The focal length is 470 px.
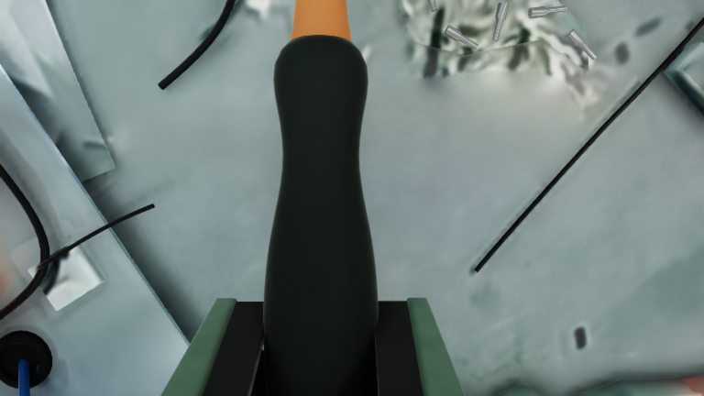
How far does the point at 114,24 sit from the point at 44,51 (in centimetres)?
2.5

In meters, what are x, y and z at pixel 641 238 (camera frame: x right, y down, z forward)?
(0.105, 0.015, 0.171)

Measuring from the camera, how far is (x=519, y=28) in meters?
0.161

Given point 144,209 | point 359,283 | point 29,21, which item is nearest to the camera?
point 359,283

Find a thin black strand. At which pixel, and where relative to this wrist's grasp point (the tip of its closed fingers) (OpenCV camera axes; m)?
(572,159), offset (0.085, -0.047, 0.059)

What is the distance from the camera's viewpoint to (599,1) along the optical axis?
0.538 feet

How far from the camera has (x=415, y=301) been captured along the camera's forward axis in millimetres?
103

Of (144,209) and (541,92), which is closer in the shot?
(144,209)

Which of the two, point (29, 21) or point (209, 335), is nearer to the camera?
point (209, 335)

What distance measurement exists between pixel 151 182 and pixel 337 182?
105mm

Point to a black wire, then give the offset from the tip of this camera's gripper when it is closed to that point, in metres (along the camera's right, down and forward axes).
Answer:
(222, 20), offset (-0.037, -0.093, 0.052)

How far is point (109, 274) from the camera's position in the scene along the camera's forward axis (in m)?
0.159

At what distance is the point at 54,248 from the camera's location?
15.9cm

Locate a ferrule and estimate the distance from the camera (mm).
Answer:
(577, 38), 157 mm

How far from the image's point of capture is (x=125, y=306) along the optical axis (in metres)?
0.160

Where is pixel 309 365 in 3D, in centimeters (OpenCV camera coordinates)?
(-0.8, 3.2, 8.9)

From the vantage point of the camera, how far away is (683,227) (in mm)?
170

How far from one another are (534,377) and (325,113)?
0.459 ft

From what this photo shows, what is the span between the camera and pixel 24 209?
0.153m

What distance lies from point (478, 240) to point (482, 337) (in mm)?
36
